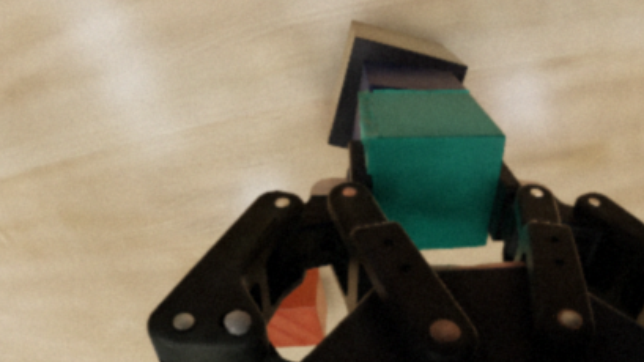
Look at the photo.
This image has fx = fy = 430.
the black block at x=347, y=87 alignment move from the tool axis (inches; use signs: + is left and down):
[1, 0]
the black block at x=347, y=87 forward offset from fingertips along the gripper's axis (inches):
3
